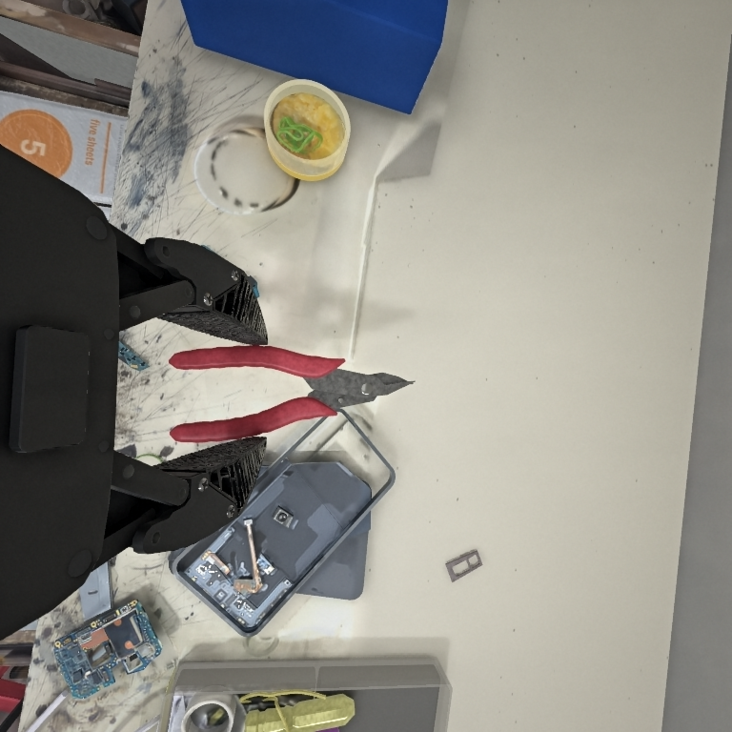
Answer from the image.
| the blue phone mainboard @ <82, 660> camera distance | 245 millimeters. |
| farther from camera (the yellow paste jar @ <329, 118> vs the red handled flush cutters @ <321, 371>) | The yellow paste jar. |
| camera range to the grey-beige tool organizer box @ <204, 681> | 248 millimeters. |
